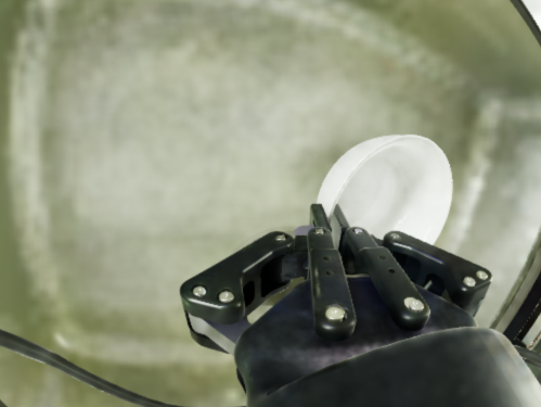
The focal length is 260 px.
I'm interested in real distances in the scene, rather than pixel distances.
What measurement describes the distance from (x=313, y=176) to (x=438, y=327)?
0.600 feet

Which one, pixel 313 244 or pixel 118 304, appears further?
pixel 118 304

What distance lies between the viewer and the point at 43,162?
6.25 inches

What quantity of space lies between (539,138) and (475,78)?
11.4cm

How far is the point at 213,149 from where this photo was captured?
0.661ft

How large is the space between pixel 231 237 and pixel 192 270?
5.2cm

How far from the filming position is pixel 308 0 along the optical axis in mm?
159

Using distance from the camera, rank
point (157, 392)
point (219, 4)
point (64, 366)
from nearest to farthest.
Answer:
point (64, 366) → point (219, 4) → point (157, 392)

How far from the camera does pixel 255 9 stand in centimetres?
16.2

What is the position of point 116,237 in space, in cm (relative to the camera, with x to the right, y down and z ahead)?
(-13.7, 3.2, 20.4)

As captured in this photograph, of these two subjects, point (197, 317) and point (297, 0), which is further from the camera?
point (297, 0)

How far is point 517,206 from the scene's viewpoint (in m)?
0.22

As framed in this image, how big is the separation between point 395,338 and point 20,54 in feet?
0.92

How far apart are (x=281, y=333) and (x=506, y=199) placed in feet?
1.14

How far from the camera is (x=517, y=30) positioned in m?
0.09

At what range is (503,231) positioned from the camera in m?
0.24

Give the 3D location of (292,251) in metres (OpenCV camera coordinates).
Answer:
(0.010, 0.022, 0.117)

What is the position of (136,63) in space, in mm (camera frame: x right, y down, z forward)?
(-102, -103, 157)

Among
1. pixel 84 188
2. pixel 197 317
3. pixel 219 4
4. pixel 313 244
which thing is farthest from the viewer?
pixel 84 188

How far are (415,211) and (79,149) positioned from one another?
0.946 feet

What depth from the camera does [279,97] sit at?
0.20 m

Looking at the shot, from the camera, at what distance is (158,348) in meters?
0.25

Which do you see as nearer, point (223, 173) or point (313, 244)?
point (313, 244)
